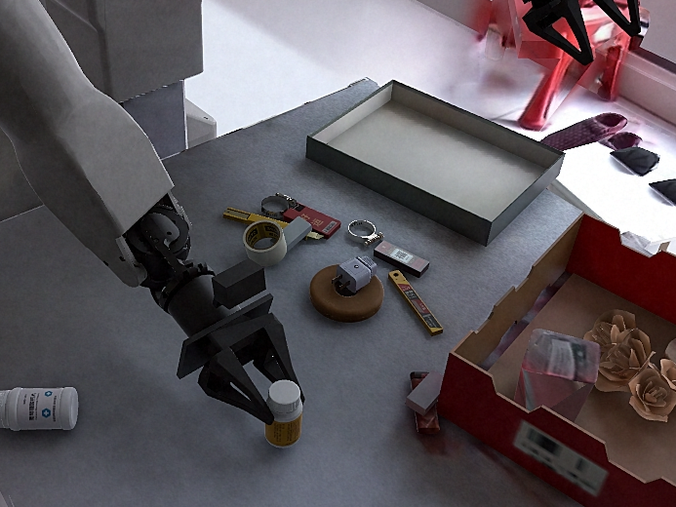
Q1. Would the brown artificial roses seen at (635, 353) be farther from the viewpoint than point (565, 447)? True or false?
A1. True.

Q2. For this image, determine the depth of the white tape roll seen at (271, 227). (in centimeters) Roughly is fine.
A2. 101 cm.

Q3. What's the depth to the grey eraser seen at (422, 400) (centimeters)? Roughly is fine.
A3. 85 cm.

Q4. Estimate depth: the small white bottle seen at (285, 423). (in centimeters) Roughly is fine.
A4. 78 cm.

Q5. How far does the grey eraser seen at (422, 400) sit from the brown artificial roses seen at (635, 353) (centimeters)? Roughly is fine.
A5. 24 cm.

Q6. Order the thick brown ring seen at (321, 295) and the open tray seen at (398, 162) by distance to the camera: which is closest?
A6. The thick brown ring.

Q7. Any idea how far the thick brown ring seen at (321, 295) is from the small white bottle seen at (285, 423) (centimeters)? Roughly is fine.
A7. 21 cm.

Q8. What is the distance between the camera and point (604, 249) (centimeters)? Roughly is fine.
A8. 99 cm.

